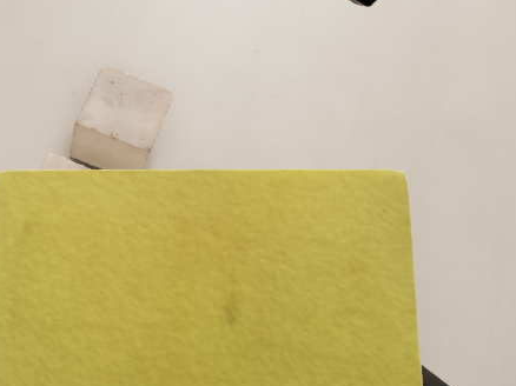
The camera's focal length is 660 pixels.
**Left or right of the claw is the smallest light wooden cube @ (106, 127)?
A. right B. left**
B

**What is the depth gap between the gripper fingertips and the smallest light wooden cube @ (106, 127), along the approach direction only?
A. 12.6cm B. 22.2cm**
B

